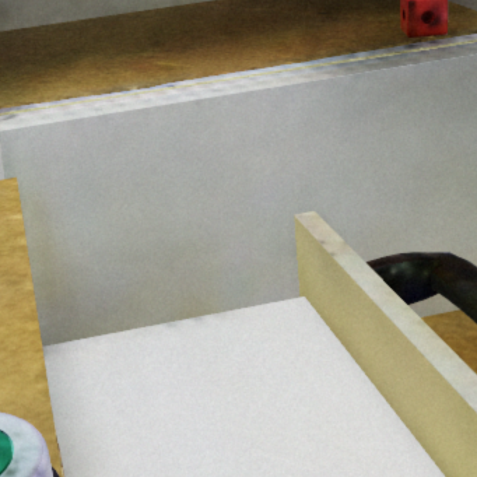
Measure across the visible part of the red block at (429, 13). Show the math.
Actual size ≈ 4.2 cm
Endpoints: (400, 13), (447, 13)
Apparent size = 447 − 400 = 47 px
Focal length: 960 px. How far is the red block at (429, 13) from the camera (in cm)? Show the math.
Distance from the camera = focal length × actual size / apparent size = 960 × 4.2 / 47 = 85.8 cm
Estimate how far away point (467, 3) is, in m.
0.93
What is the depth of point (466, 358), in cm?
79.9
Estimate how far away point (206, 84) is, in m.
0.79
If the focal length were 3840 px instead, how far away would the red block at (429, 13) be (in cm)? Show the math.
Distance from the camera = focal length × actual size / apparent size = 3840 × 4.2 / 47 = 343.1 cm
